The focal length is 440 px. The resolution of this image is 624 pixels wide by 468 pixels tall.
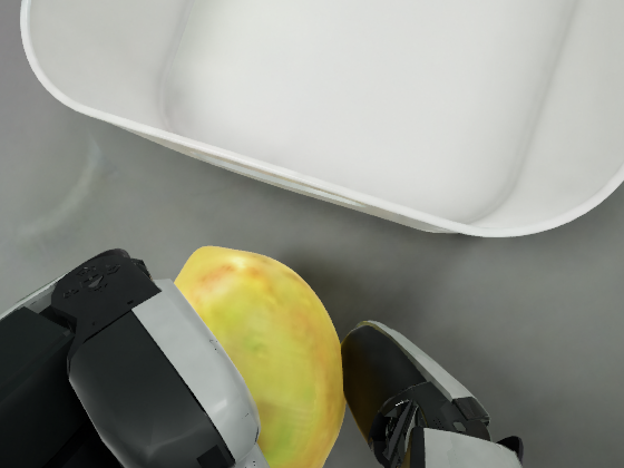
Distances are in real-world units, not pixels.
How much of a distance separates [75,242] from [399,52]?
0.654ft

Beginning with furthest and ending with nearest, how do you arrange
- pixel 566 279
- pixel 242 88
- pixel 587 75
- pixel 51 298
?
pixel 242 88
pixel 566 279
pixel 587 75
pixel 51 298

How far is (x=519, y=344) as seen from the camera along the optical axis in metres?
0.206

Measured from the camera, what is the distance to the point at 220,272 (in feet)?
0.479

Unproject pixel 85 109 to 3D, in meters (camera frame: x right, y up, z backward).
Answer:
(-0.076, 0.042, -0.146)

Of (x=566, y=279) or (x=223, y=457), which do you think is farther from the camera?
(x=566, y=279)

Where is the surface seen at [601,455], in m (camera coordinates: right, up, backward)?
(0.126, -0.097, -0.198)

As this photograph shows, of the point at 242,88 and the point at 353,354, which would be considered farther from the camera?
the point at 242,88

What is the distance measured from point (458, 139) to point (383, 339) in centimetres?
11.5

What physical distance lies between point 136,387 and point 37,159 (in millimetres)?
240

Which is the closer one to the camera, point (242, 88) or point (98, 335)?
point (98, 335)

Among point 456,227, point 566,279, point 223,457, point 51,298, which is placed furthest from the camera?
point 566,279

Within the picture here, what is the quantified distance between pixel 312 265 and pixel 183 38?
0.142 meters

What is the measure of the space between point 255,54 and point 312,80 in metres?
0.035

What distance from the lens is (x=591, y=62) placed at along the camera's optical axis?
0.562ft

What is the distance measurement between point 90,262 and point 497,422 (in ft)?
0.631

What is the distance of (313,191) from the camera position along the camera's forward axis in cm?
17.5

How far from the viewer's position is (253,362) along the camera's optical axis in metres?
0.130

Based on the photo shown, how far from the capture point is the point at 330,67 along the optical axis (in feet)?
0.741

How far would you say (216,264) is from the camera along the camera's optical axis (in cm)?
15.0

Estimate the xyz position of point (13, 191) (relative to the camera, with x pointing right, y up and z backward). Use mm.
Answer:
(-171, 25, -246)

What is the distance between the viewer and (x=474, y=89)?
0.708 feet

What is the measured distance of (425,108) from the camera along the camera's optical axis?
21.8 cm
